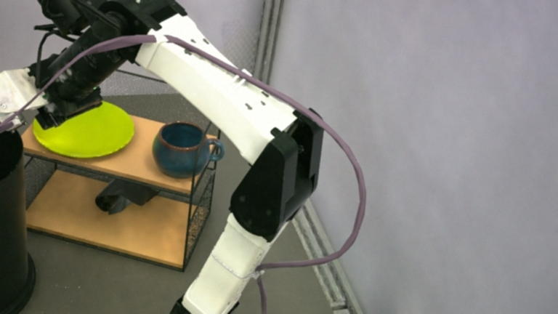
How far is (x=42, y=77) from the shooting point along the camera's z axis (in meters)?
0.98

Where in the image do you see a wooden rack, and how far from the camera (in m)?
(170,220), 1.412 m

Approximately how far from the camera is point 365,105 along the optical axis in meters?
1.37

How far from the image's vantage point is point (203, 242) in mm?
1401

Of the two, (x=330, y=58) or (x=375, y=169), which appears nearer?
(x=375, y=169)

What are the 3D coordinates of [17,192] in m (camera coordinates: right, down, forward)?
(-0.359, 0.048, 1.112)

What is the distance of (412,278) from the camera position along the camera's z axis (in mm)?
1255

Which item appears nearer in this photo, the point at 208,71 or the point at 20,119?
the point at 208,71

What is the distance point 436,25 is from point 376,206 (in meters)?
0.34

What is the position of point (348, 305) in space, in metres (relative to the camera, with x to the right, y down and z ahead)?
(0.120, 0.256, 1.400)

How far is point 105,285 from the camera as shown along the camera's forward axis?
1288 mm

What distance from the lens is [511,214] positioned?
1.00 meters

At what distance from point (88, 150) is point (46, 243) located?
0.630 feet

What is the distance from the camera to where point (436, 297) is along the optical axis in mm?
1190

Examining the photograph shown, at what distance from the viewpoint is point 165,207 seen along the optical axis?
1.44m

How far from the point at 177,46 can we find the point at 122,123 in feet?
1.60

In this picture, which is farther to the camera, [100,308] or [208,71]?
[100,308]

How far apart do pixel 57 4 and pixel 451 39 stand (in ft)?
1.71
